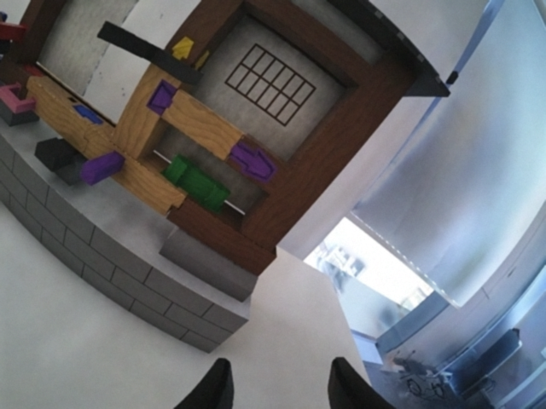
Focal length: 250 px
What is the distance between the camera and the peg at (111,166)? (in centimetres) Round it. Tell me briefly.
It's about 15 cm away.
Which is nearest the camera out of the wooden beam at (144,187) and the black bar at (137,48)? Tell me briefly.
It looks like the black bar is nearer.
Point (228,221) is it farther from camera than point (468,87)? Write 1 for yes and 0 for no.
0
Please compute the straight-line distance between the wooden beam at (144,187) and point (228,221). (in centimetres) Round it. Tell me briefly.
Around 7 cm.
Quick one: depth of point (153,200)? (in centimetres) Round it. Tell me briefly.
About 18 cm from the camera.
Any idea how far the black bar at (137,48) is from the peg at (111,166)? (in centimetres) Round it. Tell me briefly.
It's about 8 cm.
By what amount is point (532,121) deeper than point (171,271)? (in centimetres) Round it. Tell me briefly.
63 cm, approximately.
